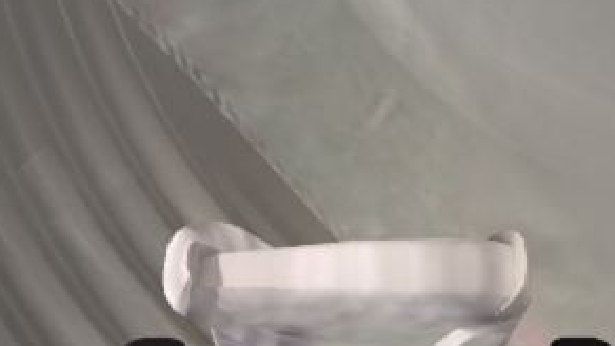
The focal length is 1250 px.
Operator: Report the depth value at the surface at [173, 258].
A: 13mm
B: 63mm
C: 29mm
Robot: B
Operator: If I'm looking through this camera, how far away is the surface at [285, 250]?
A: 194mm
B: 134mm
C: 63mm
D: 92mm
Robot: C
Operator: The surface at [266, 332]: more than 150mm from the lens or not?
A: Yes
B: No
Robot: B
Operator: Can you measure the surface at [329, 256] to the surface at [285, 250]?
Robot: 2mm.
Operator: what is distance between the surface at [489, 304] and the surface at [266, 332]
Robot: 12mm.
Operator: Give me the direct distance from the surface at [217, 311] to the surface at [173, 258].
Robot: 4mm.
